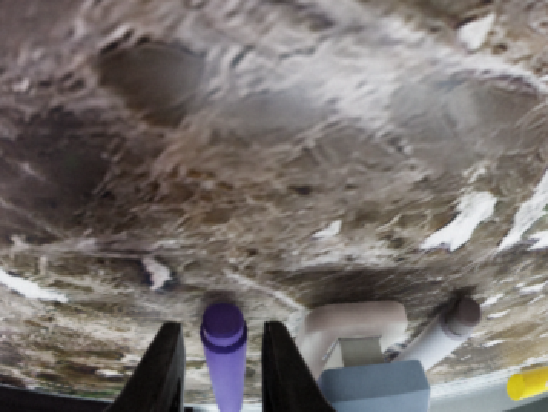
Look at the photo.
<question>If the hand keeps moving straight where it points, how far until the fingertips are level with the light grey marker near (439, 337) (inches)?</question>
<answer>0.4 in</answer>
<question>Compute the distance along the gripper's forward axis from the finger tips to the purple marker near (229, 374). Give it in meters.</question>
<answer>0.010 m</answer>
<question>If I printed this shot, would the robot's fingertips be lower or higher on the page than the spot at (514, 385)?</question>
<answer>Higher</answer>
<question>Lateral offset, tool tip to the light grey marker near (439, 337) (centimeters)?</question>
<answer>7.9 cm right</answer>
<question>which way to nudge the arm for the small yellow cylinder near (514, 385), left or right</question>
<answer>Right</answer>
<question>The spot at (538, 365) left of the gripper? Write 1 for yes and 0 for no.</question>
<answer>0</answer>
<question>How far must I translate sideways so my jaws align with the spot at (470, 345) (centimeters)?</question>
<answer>13.3 cm right</answer>
